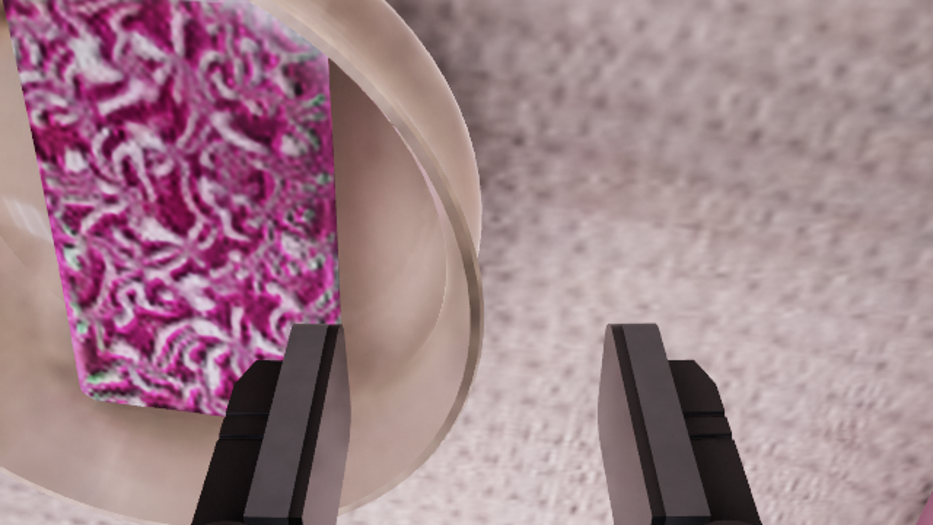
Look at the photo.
How much further along its pointing direction must the tool tip go to reach the level of the spot at <352, 344>? Round it.
=> 2 inches in the pointing direction.
In which lateral direction, left or right, does the spot at <786, 378> sit relative to the gripper?
=> Should be right.
lateral delta fingertips to the spot at <92, 78>
Round it.
=> Around 3 inches to the left.
How far apart sideways are the gripper tips and the spot at <352, 344>, and in what direction? Round it.
=> Approximately 1 inch to the left.
